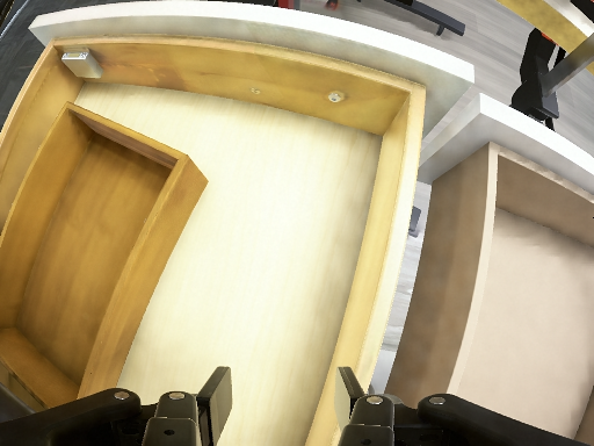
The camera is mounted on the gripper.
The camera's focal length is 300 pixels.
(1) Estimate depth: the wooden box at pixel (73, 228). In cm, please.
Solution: 24.5
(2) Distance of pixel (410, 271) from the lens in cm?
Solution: 101.0
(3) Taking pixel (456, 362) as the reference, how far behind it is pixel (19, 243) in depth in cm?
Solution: 3.5
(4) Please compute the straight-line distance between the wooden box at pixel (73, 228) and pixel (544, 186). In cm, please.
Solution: 45.5
